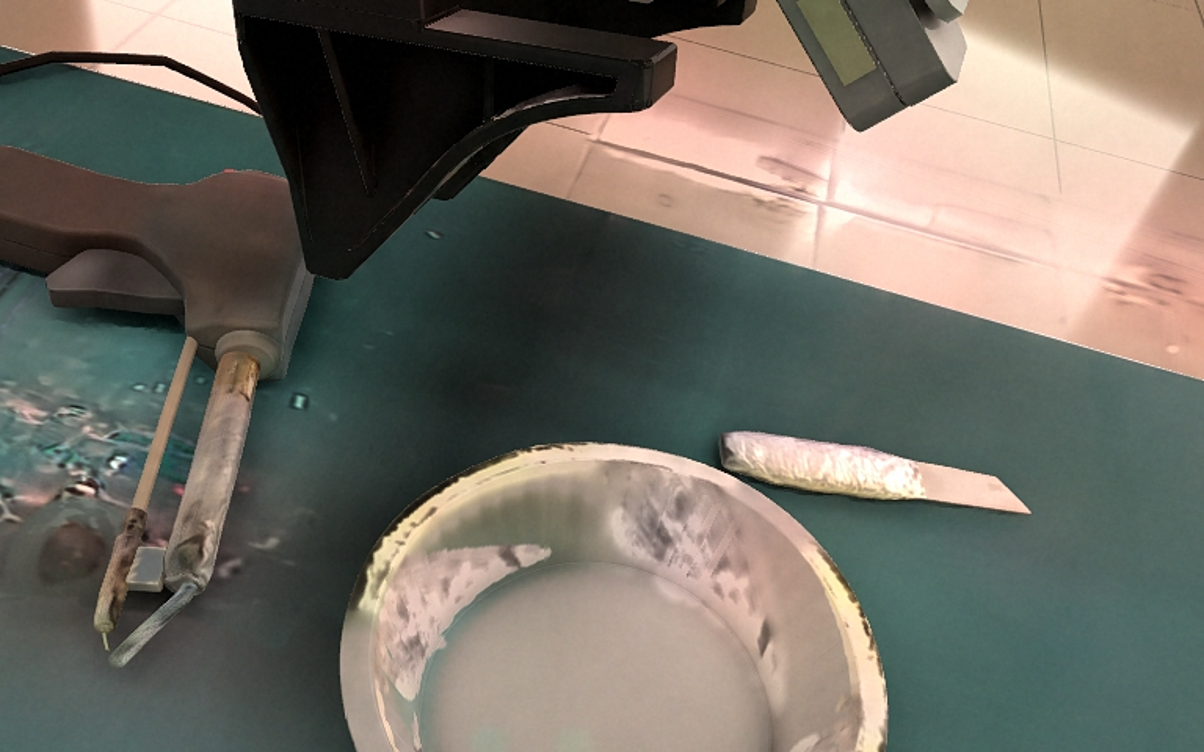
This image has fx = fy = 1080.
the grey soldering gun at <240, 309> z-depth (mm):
345
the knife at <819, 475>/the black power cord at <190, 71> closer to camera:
knife
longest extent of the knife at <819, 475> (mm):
107
